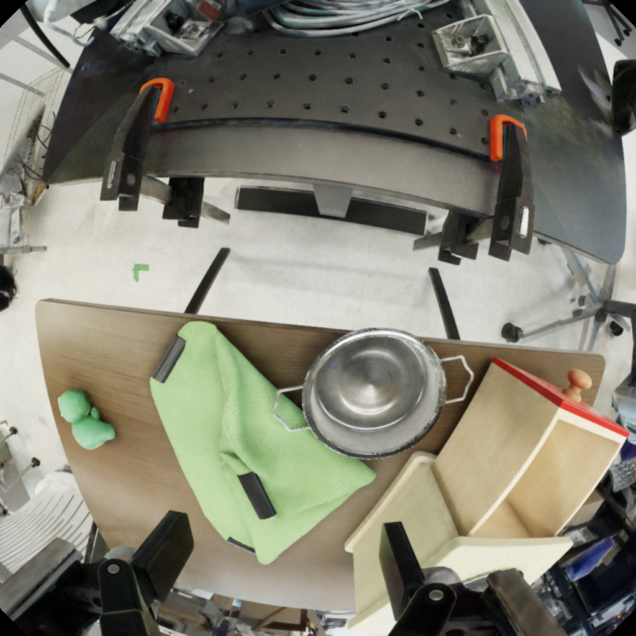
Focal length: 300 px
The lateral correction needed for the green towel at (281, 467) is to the left.
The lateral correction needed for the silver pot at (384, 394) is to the right.
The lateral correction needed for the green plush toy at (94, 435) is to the left.
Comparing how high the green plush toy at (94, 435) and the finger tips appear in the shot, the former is higher.
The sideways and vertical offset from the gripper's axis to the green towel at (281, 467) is 0.02 meters to the left and 0.04 meters down.
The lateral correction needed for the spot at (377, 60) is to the right.
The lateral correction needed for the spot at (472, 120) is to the right.
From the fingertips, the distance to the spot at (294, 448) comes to 0.11 meters.
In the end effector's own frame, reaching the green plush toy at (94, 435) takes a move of 0.21 meters to the left, 0.03 meters down and 0.12 meters forward.
